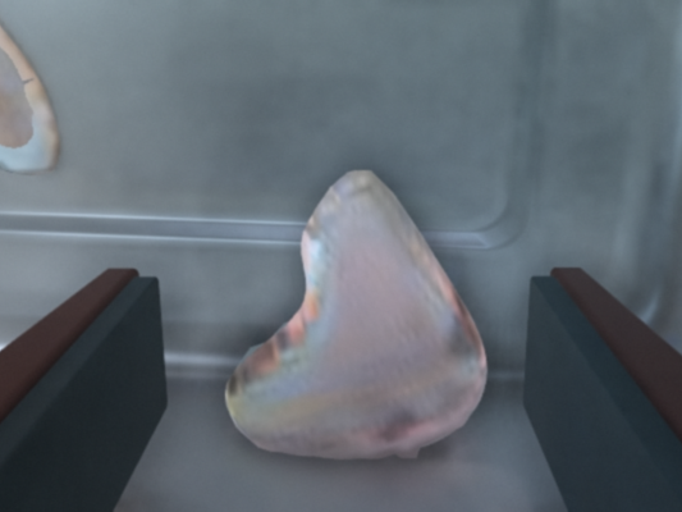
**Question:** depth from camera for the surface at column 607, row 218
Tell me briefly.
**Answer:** I'd estimate 5.0in.

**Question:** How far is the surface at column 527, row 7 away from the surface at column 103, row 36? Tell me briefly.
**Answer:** Best guess: 2.5in.

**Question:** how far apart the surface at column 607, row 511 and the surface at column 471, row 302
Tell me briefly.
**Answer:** 2.3in or so.

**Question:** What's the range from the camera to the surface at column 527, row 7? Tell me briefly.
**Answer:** 4.6in from the camera.

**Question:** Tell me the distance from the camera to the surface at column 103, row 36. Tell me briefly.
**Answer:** 4.7in from the camera.

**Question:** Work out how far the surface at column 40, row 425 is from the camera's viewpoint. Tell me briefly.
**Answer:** 2.7in, roughly.

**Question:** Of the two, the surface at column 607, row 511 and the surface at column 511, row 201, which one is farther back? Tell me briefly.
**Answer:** Farther: the surface at column 511, row 201

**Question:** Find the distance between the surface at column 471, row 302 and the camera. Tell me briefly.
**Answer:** The surface at column 471, row 302 sits about 5.1in away.

